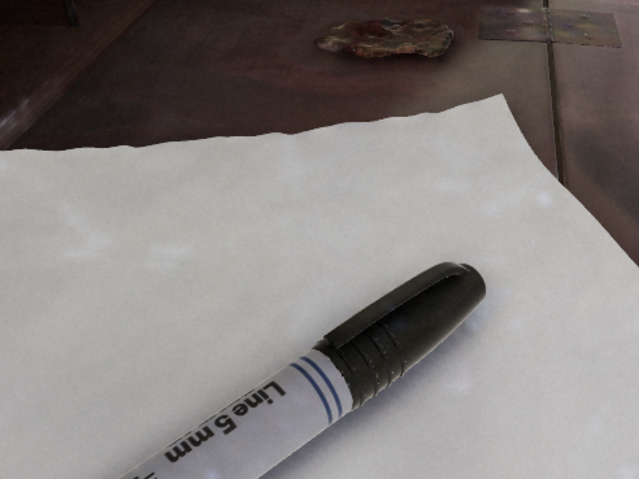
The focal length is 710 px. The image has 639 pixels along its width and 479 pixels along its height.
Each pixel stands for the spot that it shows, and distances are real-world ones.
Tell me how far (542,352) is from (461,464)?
0.04m

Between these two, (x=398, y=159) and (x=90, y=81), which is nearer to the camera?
(x=398, y=159)

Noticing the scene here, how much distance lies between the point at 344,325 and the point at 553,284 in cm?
7.5

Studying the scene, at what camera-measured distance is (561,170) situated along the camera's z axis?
0.26 meters

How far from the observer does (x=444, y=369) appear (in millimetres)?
190

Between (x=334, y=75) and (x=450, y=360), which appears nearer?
(x=450, y=360)

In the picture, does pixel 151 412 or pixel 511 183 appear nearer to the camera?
pixel 151 412

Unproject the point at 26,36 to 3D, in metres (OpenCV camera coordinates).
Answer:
(-0.146, -0.102, 0.369)

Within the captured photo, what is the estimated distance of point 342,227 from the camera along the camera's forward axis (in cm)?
24.0

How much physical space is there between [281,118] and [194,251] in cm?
8.9

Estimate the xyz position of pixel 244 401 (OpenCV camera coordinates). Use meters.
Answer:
(-0.017, 0.037, 0.164)

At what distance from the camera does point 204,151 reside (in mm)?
280

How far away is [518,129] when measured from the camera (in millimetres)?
276

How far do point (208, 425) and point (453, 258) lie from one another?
98 mm

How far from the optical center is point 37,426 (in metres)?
0.19

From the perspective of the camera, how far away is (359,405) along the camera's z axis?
17.5 centimetres

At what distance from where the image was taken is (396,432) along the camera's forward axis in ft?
0.58
